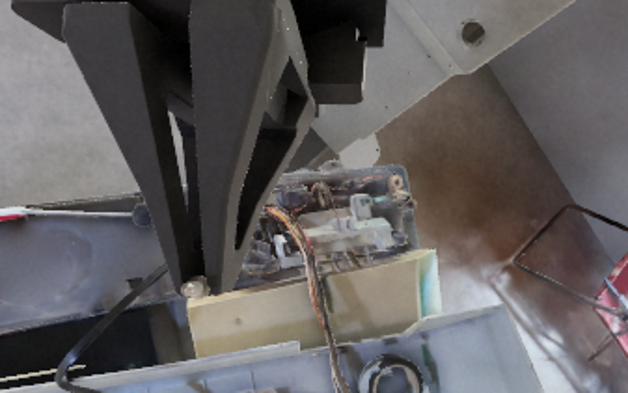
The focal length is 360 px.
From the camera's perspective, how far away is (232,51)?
0.295 ft

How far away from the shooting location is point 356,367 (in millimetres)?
307

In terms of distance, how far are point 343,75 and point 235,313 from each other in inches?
9.17

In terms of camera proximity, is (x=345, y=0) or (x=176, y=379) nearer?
(x=345, y=0)

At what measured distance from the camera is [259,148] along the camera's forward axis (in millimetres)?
137

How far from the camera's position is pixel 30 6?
0.10 meters

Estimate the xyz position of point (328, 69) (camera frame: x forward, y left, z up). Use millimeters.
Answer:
(131, -5, 41)

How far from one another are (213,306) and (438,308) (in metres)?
0.24

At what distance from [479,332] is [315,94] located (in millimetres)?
269

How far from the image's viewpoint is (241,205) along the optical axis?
12.7cm

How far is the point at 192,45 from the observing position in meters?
0.09

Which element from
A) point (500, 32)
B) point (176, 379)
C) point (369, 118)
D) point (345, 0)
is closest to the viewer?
point (345, 0)

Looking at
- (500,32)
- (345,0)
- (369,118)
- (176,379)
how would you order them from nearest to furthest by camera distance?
(345,0) → (176,379) → (500,32) → (369,118)

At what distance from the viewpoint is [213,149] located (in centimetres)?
9.7

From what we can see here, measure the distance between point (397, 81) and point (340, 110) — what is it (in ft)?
0.58

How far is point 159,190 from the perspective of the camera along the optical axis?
0.325ft

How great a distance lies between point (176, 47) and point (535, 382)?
31.4cm

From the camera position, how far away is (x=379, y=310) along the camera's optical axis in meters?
0.34

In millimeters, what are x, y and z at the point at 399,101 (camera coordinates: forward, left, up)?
(617, -137, 142)

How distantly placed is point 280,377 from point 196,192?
230 mm

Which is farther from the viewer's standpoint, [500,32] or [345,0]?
[500,32]

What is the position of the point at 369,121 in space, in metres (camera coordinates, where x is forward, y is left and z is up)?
(0.707, -0.102, 0.127)
